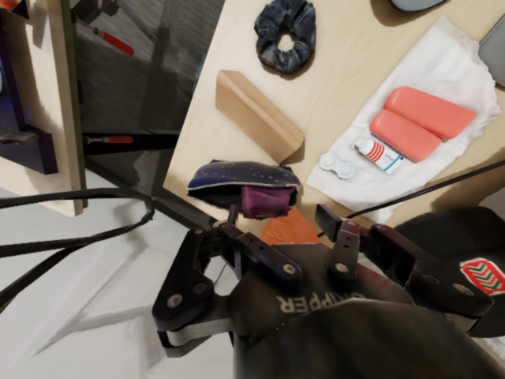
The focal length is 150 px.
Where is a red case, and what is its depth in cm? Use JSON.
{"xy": [449, 125], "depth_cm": 21.7}
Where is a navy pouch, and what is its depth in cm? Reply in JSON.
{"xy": [211, 178], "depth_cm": 21.0}
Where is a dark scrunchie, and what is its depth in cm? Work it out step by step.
Pixel: (305, 36)
Endpoints: (258, 37), (316, 37)
Size in the image = 316 - 258 = 58 px
True size ~ 8.6 cm
Distance = focal length * true size / size in the image = 150 * 8.6 / 58 = 22.2 cm
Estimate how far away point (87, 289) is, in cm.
68.4
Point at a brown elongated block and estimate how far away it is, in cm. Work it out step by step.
Pixel: (264, 121)
Endpoints: (216, 79), (295, 151)
Size in the image = sqrt((295 - 216)**2 + (151 - 79)**2) = 107 px
True size ~ 16.0 cm
Distance = focal length * true size / size in the image = 150 * 16.0 / 107 = 22.4 cm
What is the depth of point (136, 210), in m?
1.150
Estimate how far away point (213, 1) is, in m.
0.821
